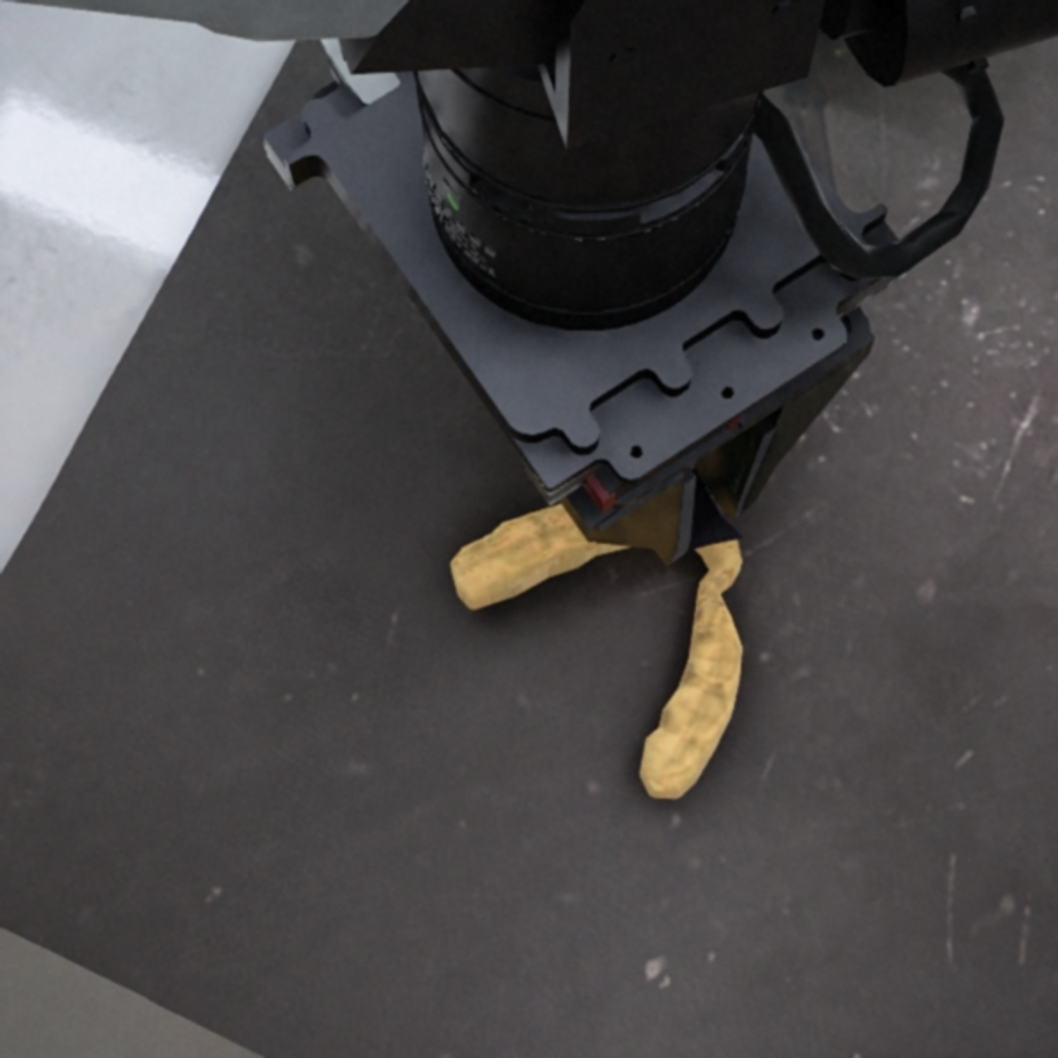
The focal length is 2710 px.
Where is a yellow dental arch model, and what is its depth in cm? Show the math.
Location: (685, 748)
Opposite edges: (670, 798), (736, 540)
Apparent size = √((736 − 670)² + (798 − 540)²) = 266 px
Real size ≈ 5.7 cm
Distance from the camera = focal length × real size ÷ apparent size = 2710 × 5.7 ÷ 266 = 58.1 cm
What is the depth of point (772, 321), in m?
0.49
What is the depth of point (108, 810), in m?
0.58
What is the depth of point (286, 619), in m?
0.59
